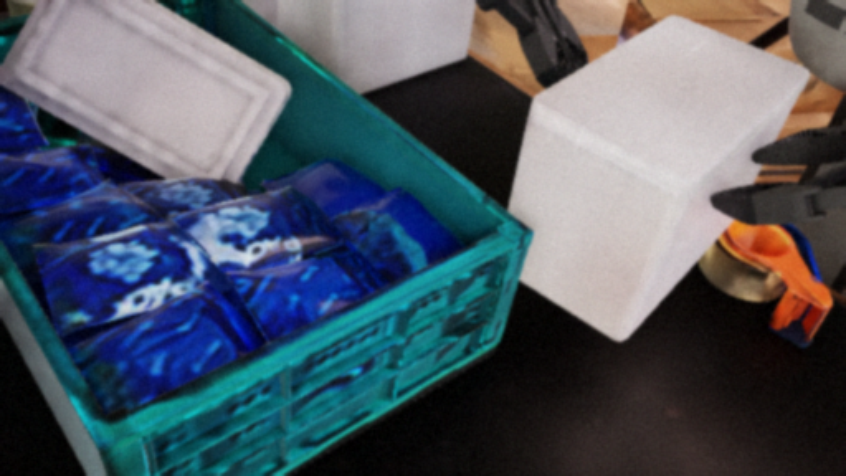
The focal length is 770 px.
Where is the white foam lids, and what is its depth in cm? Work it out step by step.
Position in the image: (126, 80)
Edges: (28, 18), (257, 148)
Size in the image = sqrt((257 - 28)^2 + (148 - 18)^2) = 263 px
True size ≈ 28.6 cm
Distance from the camera = focal length * true size / size in the image = 770 * 28.6 / 263 = 83.7 cm
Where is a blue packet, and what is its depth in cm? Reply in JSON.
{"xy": [91, 268], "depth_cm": 65.5}
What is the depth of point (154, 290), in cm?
65.7
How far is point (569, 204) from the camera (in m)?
0.688
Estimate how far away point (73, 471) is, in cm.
66.1
